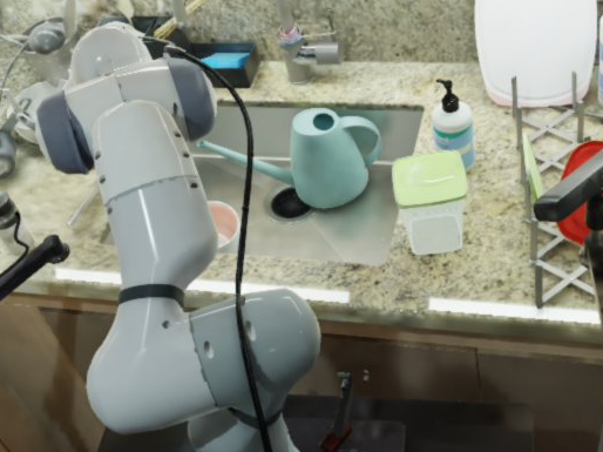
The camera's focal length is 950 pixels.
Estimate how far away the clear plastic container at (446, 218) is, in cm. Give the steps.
Physical size ~ 8.7 cm
Edges: (407, 233), (463, 223)
Size in the image = sqrt((463 - 407)**2 + (233 - 223)**2) = 57 px
Distance = focal length * physical size / size in the image = 950 * 8.7 / 57 = 145.0 cm
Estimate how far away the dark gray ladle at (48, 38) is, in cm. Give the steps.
Physical size ~ 6.5 cm
Edges: (29, 38), (65, 38)
Size in the image = 65 - 29 = 36 px
Distance = focal length * physical size / size in the image = 950 * 6.5 / 36 = 171.5 cm
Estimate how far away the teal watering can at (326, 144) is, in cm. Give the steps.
Physical size ~ 18.1 cm
Edges: (296, 192), (345, 116)
Size in the image = sqrt((345 - 296)**2 + (192 - 116)**2) = 90 px
Distance = focal length * physical size / size in the image = 950 * 18.1 / 90 = 191.1 cm
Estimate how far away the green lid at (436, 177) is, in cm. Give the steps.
Physical size ~ 11.0 cm
Edges: (393, 184), (465, 174)
Size in the image = sqrt((465 - 393)**2 + (184 - 174)**2) = 73 px
Distance = focal length * physical size / size in the image = 950 * 11.0 / 73 = 143.2 cm
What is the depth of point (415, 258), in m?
1.509
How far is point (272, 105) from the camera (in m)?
1.859
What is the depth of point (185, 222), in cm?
101.8
